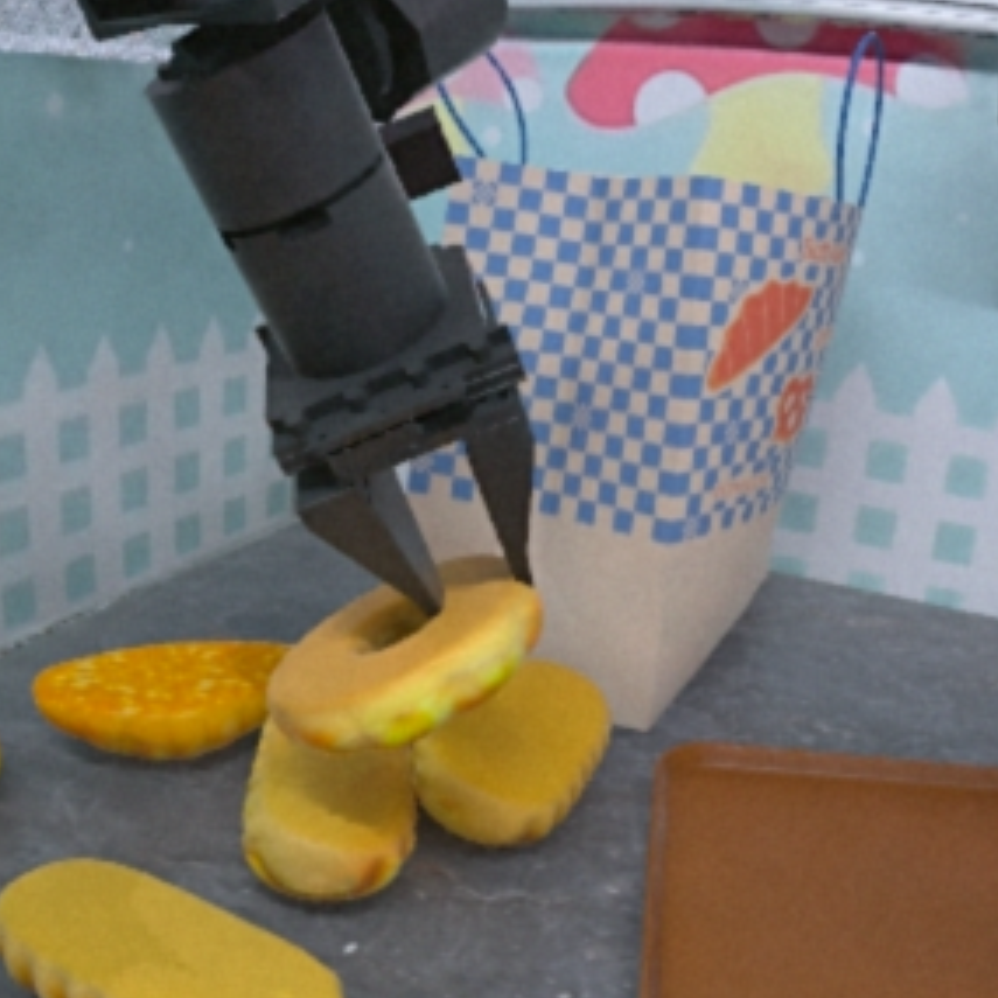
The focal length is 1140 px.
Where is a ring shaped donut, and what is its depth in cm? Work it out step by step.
Location: (365, 663)
Endpoints: (283, 731), (528, 587)
Apparent span = sqrt((528 - 283)**2 + (731 - 587)**2) = 284 px
Real span ~ 9.3 cm
Depth = focal length * real span / apparent span = 1140 * 9.3 / 284 = 37.3 cm
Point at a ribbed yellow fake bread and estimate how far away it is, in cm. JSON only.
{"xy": [89, 915], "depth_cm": 32.7}
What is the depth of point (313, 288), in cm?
31.7
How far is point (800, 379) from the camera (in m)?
0.584
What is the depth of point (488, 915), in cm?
41.4
